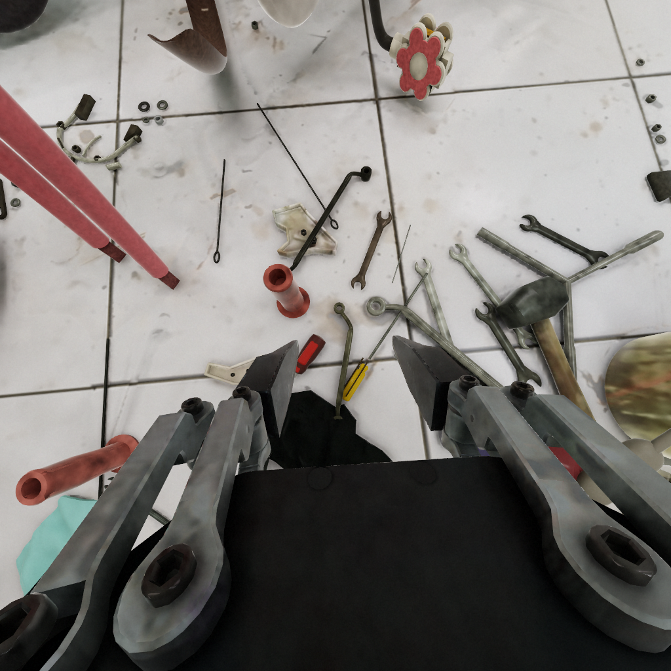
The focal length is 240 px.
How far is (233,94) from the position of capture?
0.355 meters

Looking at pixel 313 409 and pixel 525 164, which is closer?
pixel 313 409

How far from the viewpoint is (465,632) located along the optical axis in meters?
0.027

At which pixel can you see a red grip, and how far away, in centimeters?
[287,291], 23.1 centimeters

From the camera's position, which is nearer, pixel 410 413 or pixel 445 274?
pixel 410 413

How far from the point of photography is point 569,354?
0.944 ft

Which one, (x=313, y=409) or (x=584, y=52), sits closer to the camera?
(x=313, y=409)

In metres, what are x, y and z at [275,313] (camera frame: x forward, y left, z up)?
(0.307, 0.078, 0.028)

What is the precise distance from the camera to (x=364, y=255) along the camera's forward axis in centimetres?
31.8

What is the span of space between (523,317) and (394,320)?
0.144m

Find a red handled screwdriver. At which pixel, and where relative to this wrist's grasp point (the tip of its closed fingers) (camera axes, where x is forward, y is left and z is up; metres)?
(312, 347), offset (0.141, 0.033, -0.011)

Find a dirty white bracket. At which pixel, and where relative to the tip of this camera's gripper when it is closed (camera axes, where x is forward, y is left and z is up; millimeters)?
(299, 227), offset (177, 53, 148)

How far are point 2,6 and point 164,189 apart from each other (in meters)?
0.346

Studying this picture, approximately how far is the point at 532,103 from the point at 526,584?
1.843 ft

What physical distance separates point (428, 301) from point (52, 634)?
0.330 meters

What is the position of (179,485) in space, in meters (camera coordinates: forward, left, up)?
(0.278, 0.184, -0.177)

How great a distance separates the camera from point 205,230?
32.4cm

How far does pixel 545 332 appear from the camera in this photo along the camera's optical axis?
280mm

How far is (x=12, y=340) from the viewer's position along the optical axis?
11.94 inches

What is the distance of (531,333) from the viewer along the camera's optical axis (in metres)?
0.302
